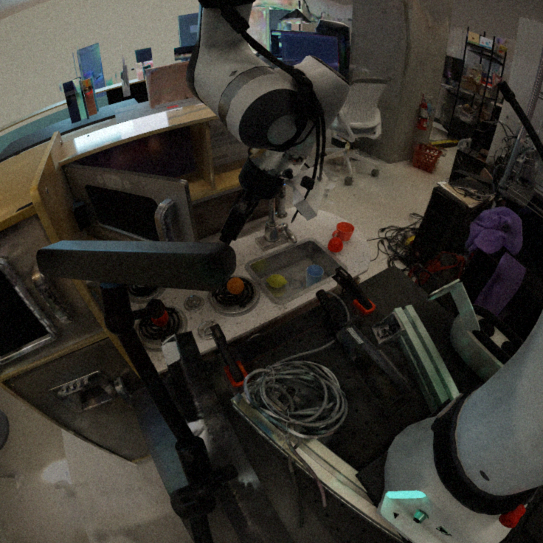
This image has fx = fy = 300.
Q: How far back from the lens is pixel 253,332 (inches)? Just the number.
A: 27.2
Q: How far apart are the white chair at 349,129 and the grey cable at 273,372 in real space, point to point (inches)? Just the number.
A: 87.8
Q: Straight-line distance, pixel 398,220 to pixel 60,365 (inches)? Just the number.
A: 84.1
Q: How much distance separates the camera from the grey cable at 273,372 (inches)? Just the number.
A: 15.2
